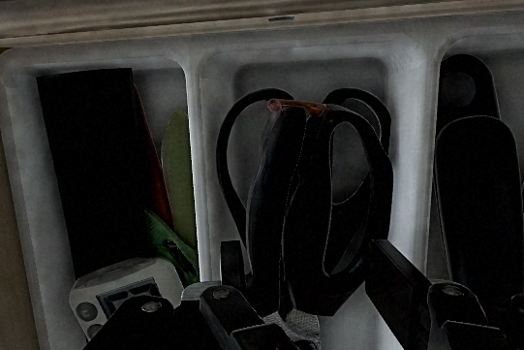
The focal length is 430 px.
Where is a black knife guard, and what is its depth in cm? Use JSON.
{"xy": [79, 143], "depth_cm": 22.7}
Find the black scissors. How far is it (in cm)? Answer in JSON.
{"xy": [225, 184], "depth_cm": 20.2}
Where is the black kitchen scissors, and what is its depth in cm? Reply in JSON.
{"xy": [310, 236], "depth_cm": 20.2}
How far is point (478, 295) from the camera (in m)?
0.18
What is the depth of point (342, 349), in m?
0.25
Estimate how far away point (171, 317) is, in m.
0.11
